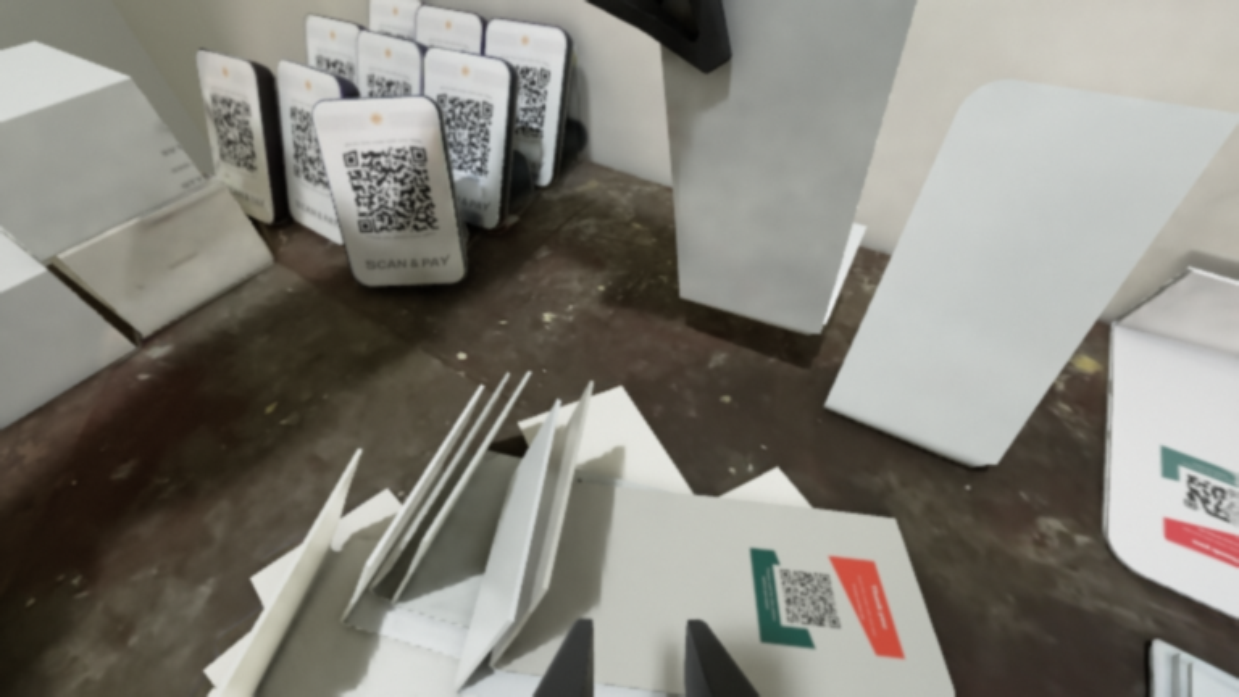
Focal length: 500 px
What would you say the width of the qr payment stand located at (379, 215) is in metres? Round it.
0.10

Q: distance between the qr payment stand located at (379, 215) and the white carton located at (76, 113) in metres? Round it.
0.20

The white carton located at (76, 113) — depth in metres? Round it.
0.35

